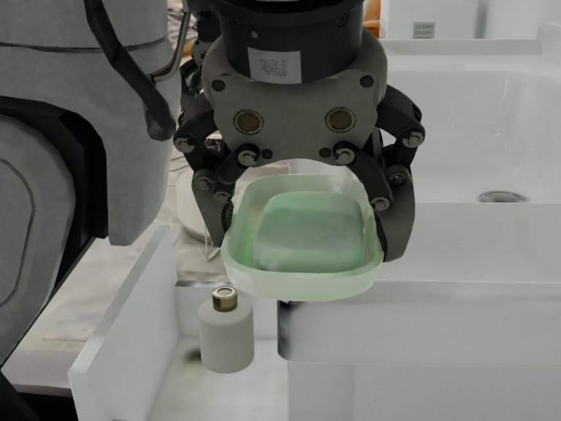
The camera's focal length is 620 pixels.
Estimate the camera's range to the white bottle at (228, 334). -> 73 centimetres.
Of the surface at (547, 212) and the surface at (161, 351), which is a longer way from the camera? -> The surface at (161, 351).
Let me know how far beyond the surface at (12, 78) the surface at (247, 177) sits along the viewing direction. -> 184 centimetres.
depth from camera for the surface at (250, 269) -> 28 centimetres.
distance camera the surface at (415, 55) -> 125 centimetres.
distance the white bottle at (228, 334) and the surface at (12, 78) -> 37 centimetres.
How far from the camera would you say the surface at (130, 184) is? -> 56 centimetres.
